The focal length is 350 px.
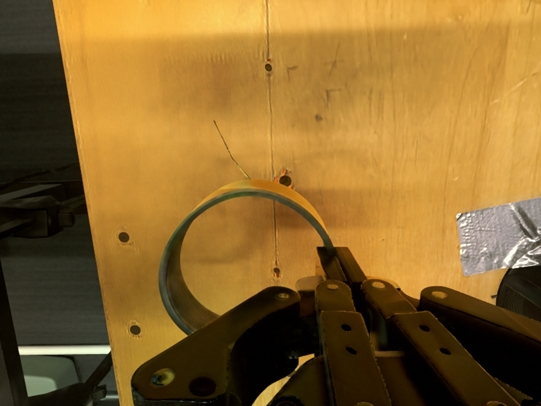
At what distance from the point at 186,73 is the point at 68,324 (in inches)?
53.46

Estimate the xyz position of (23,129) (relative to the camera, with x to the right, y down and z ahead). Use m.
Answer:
(-0.804, -0.241, 1.109)

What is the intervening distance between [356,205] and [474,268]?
0.329 feet

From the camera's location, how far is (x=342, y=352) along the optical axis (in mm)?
83

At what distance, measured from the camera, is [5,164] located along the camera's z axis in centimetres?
113.8

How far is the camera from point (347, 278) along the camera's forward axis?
0.14 metres

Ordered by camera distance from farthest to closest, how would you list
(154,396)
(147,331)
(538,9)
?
(147,331)
(538,9)
(154,396)

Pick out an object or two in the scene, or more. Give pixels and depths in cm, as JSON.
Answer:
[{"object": "hollow ring", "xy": [178, 307], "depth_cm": 16.4}]

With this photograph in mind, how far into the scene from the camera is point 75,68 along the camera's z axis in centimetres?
23.8

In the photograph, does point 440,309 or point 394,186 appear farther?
point 394,186

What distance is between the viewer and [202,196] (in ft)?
0.84

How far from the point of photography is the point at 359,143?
0.24 meters

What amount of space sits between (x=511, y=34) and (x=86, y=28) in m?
0.28

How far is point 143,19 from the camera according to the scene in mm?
229

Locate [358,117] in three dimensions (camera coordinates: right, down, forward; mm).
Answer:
(60, -59, 240)

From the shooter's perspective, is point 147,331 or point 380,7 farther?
point 147,331

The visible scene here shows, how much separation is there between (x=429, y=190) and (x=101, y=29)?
0.25 m

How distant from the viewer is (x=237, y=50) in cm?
23.2
